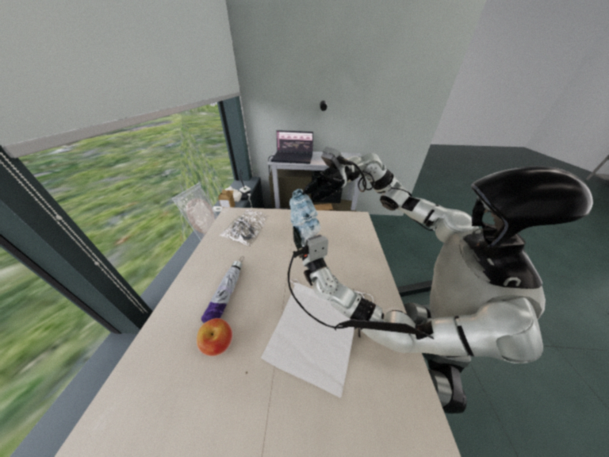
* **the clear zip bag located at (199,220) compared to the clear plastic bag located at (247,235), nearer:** the clear plastic bag
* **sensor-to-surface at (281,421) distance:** 42.8 cm
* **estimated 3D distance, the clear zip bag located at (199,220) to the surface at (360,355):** 122.6 cm
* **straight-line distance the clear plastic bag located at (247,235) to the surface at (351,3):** 176.7 cm
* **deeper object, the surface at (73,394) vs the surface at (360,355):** the surface at (73,394)
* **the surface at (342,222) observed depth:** 100.1 cm
